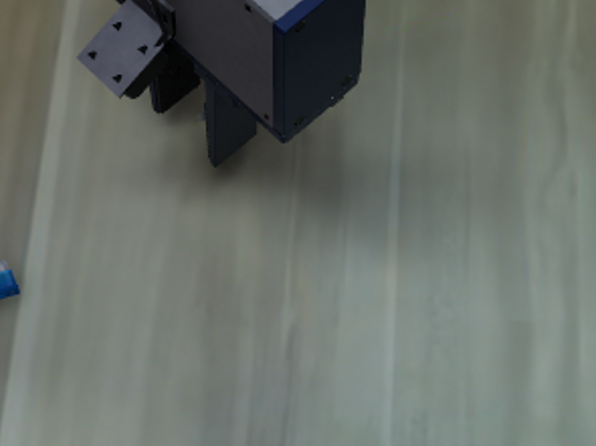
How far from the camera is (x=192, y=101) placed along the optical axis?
2.827 feet

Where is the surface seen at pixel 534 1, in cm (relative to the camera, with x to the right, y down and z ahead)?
(11.7, -11.0, 89.0)

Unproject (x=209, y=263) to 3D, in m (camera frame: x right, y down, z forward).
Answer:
(-0.041, 0.019, 0.822)

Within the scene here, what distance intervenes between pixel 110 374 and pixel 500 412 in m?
0.172

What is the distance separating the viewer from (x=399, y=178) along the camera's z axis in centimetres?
84.3

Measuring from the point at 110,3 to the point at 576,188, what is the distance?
24.7cm

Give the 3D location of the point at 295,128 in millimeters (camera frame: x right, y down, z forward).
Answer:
(-1, -38, 719)

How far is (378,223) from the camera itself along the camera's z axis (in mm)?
832

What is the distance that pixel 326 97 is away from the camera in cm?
72.0

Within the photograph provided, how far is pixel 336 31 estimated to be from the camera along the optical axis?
2.236 ft

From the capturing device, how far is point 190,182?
33.12 inches

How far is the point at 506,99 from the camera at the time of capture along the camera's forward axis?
0.863m

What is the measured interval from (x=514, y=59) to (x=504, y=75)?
0.011 metres

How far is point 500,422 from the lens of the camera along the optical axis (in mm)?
788

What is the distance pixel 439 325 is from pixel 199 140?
146 mm

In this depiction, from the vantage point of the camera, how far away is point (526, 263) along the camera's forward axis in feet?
2.702
